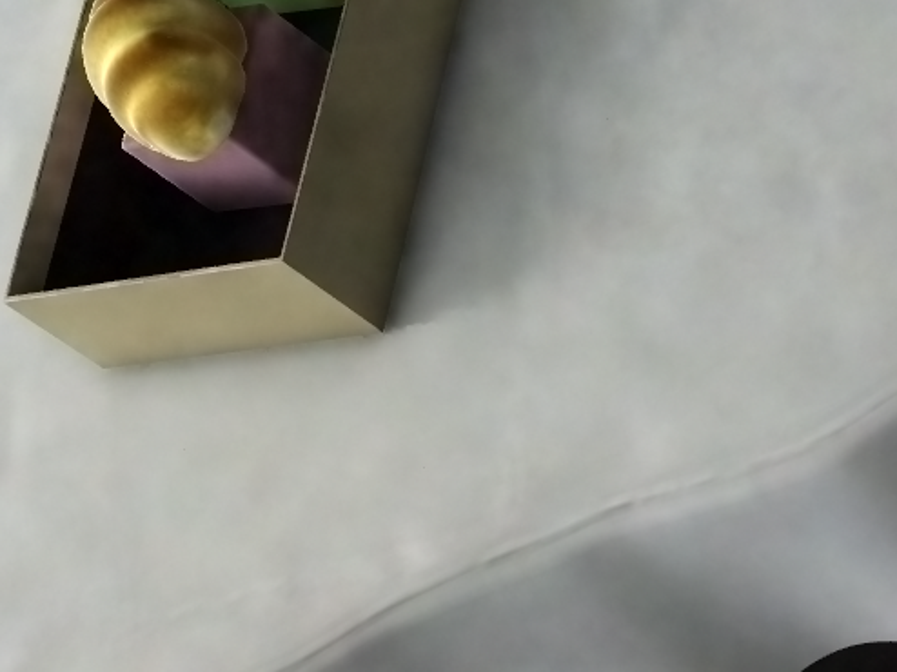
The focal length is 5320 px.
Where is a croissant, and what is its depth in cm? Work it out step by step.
Pixel: (169, 44)
Edge pixels: (112, 117), (224, 5)
Apparent size = sqrt((224 - 112)**2 + (117 - 5)**2) = 158 px
Physical size ~ 6.6 cm
Distance from the camera = focal length * physical size / apparent size = 5320 * 6.6 / 158 = 222.2 cm
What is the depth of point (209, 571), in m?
2.165
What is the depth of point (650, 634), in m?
2.071
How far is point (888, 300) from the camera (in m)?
2.000
